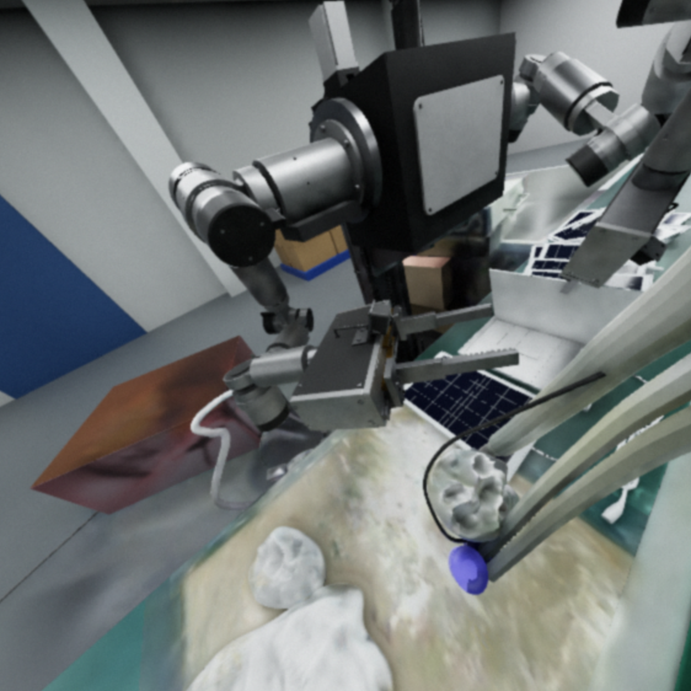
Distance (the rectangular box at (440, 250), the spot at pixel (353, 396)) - 91.6 centimeters
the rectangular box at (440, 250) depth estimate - 88.3 centimeters
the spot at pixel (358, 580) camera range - 31.2 centimeters
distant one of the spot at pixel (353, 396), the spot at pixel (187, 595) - The spot at pixel (187, 595)
